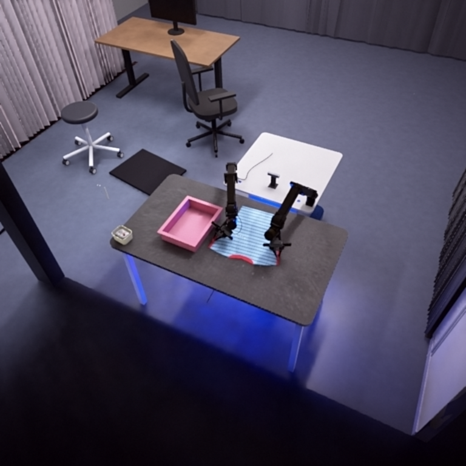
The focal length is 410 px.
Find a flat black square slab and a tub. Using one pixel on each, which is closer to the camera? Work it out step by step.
Flat black square slab: pixel (150, 187), depth ~ 403.5 cm
Tub: pixel (183, 229), depth ~ 267.7 cm
Comparison: 267.7 < 403.5
Answer: tub
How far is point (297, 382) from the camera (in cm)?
274.3
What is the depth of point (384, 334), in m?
2.961
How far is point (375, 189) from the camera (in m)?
3.991
